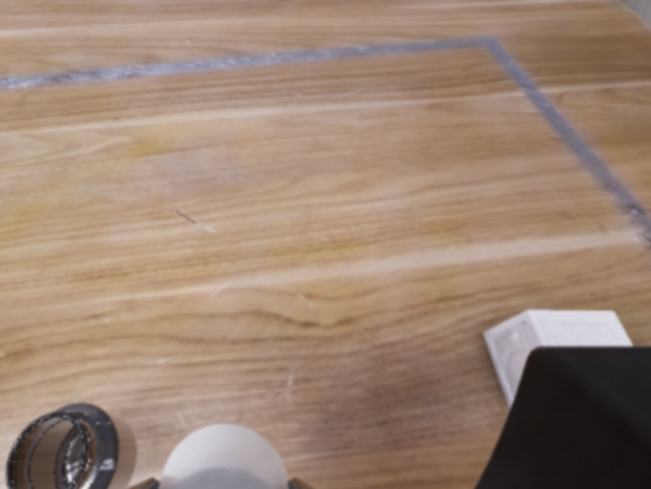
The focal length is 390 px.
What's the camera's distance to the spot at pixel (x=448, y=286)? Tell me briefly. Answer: Somewhere near 33.6 centimetres.
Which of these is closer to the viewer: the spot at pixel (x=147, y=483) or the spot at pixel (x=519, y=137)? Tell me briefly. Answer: It looks like the spot at pixel (x=147, y=483) is nearer.
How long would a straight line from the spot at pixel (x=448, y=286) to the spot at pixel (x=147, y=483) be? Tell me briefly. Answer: Best guess: 26.7 centimetres.
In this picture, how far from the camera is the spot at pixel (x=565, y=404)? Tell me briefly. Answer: Roughly 2.8 centimetres from the viewpoint.
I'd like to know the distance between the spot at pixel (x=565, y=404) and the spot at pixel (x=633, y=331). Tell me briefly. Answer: About 37.9 centimetres, straight-line.
